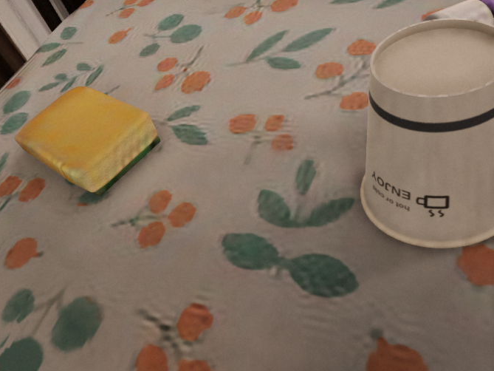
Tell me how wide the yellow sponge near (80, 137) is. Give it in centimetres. 7
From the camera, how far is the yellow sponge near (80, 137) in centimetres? 33
